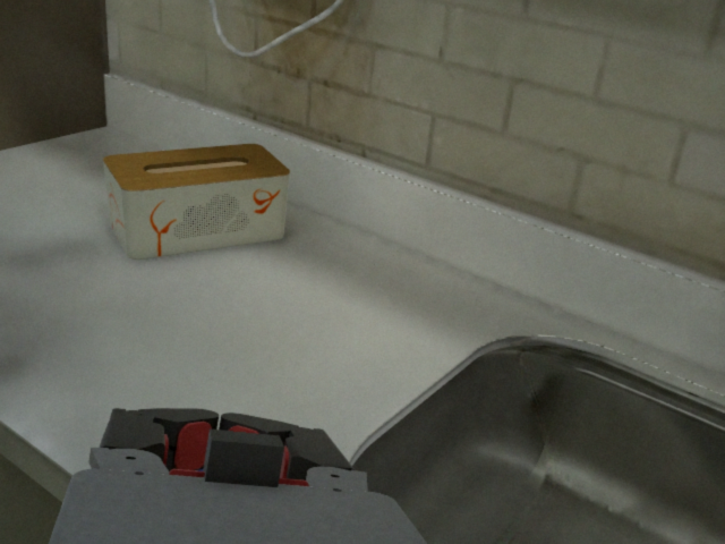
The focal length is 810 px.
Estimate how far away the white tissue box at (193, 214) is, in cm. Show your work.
Physical span ≈ 22.9 cm
Opposite edges: (108, 210), (285, 220)
Span in the image = √((285 - 108)² + (220 - 210)²) = 177 px
Depth = focal length × physical span / span in the image = 810 × 22.9 / 177 = 104.8 cm
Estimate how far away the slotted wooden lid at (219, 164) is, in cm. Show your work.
Physical span ≈ 22.1 cm
Opposite edges: (112, 174), (278, 160)
Span in the image = √((278 - 112)² + (174 - 160)²) = 167 px
Depth = focal length × physical span / span in the image = 810 × 22.1 / 167 = 107.2 cm
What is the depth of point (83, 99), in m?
1.401
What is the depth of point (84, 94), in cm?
139.9
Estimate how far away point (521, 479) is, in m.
0.974
